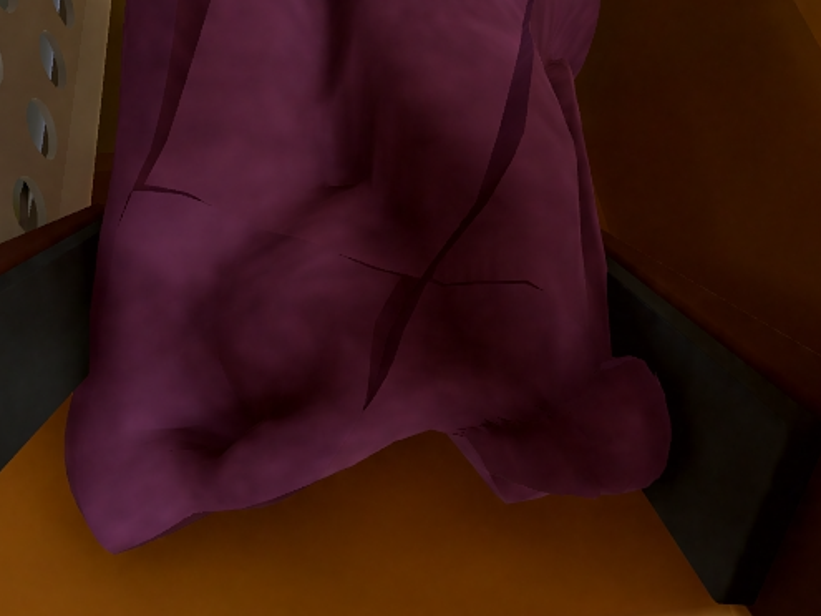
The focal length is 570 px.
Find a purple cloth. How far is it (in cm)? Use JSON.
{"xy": [267, 125], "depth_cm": 7.3}
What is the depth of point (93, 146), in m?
0.128
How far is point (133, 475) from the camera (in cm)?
8.6
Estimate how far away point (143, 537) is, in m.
0.093
